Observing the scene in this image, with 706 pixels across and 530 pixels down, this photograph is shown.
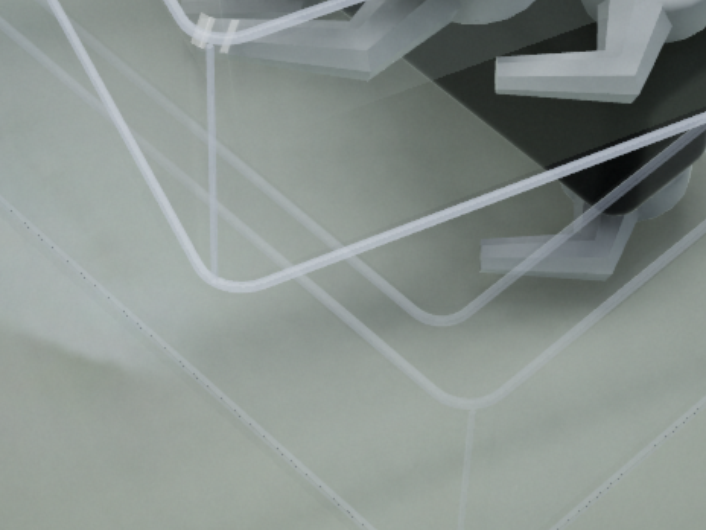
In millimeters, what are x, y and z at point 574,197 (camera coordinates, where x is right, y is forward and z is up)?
(40, 498, 12)

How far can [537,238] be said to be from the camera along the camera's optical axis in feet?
1.601

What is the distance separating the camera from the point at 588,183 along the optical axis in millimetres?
480

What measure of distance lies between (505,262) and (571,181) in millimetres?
19

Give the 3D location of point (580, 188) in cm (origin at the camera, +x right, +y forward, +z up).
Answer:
(4.0, 48.3, 1.4)

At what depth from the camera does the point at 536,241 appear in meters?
0.487

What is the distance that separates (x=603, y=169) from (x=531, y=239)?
0.071 ft

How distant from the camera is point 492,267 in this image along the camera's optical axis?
1.600 ft

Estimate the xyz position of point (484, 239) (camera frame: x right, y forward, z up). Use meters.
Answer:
(0.023, 0.489, 0.004)

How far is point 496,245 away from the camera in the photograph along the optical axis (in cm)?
48.7

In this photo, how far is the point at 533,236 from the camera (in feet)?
1.603

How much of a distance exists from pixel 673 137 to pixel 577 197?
0.091ft

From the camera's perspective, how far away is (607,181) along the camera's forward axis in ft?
1.561

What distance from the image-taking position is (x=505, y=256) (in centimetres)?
48.6

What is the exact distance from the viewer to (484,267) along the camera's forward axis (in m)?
0.488
